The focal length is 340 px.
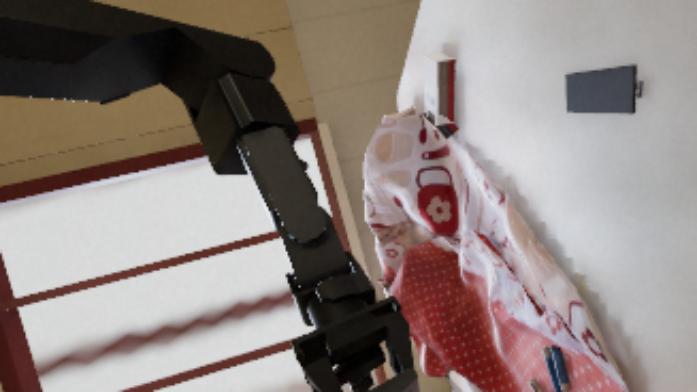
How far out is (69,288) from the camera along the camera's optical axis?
1235 mm

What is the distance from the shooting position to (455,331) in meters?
0.52

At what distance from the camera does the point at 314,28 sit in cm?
128.6

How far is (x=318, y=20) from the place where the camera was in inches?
50.72

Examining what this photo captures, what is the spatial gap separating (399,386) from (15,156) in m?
1.52

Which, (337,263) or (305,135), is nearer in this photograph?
(337,263)

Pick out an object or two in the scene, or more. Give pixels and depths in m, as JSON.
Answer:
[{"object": "small carton", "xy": [440, 107], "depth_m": 0.414}, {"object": "black battery cover", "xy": [591, 88], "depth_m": 0.180}]

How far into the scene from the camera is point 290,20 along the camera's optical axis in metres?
1.29

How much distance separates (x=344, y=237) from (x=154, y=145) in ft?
2.29

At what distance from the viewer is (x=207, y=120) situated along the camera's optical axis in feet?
1.53

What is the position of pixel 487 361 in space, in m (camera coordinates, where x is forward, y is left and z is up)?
(0.469, -0.221, -0.258)

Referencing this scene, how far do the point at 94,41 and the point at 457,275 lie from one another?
0.55 metres

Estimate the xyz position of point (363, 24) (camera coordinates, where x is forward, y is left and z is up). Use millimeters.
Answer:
(1277, -84, 612)

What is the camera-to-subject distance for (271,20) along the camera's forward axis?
1.29 m

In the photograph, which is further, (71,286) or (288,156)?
(71,286)

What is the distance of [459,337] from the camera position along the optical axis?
20.11 inches

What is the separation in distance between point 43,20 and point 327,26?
1.05 metres

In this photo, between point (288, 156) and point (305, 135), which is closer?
point (288, 156)
